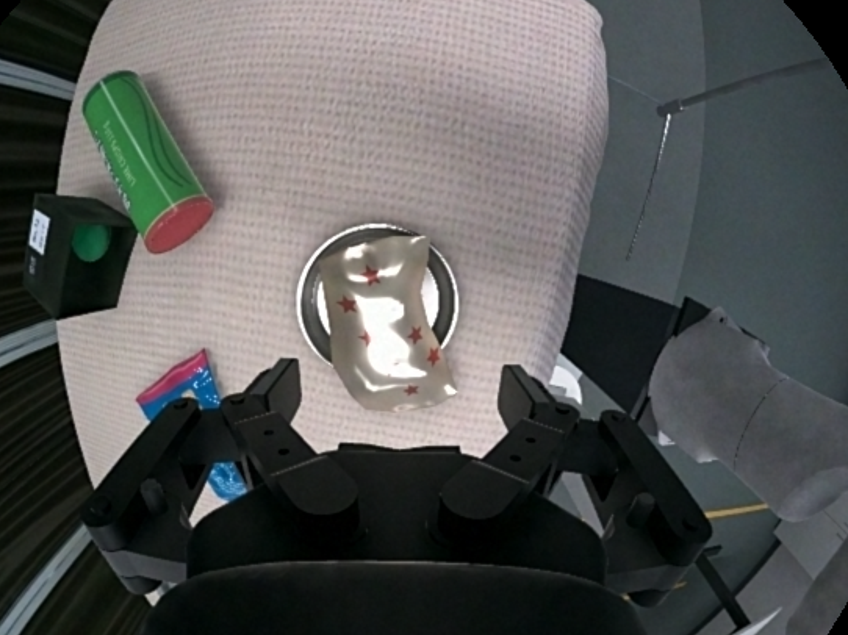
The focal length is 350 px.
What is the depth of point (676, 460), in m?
1.21
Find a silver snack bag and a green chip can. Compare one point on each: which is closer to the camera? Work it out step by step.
Silver snack bag: at (388, 374), depth ~ 28.7 cm
Green chip can: at (158, 175), depth ~ 21.8 cm
Comparison: 21.8 < 28.7
Answer: green chip can
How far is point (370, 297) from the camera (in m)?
0.27
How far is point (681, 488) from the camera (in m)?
0.06
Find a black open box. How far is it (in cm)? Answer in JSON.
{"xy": [44, 258], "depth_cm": 21.2}
